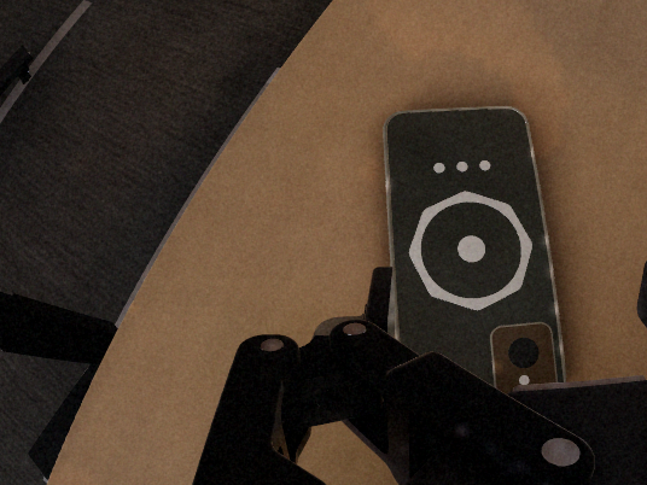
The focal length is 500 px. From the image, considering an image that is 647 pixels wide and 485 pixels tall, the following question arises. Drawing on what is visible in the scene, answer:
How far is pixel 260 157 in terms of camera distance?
0.857ft

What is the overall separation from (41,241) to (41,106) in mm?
410

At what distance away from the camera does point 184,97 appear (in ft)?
3.844

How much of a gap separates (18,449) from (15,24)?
1312mm

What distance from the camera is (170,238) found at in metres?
0.257

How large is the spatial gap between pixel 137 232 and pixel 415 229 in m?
0.979

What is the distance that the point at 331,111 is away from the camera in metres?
0.262

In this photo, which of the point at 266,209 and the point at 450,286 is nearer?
the point at 450,286

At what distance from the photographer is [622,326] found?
20.6cm

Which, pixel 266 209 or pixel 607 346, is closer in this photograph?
pixel 607 346

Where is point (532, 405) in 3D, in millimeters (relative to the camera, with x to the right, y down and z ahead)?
(39, 32, 87)

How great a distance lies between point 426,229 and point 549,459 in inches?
6.48

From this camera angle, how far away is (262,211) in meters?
0.252

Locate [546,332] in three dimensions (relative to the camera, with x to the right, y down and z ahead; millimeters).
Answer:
(95, 40, 201)

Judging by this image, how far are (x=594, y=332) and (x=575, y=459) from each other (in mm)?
169

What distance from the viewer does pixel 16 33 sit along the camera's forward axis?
1.390 m

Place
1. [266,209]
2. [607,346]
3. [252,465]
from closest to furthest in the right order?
[252,465], [607,346], [266,209]

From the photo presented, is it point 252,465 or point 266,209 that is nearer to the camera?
point 252,465

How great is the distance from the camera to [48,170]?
3.889 feet

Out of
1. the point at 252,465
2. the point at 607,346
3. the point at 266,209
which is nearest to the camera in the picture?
the point at 252,465

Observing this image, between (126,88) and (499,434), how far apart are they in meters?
1.337

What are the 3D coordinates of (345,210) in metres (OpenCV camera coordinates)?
(0.011, -0.016, 0.245)

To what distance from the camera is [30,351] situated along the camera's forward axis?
2.343 ft
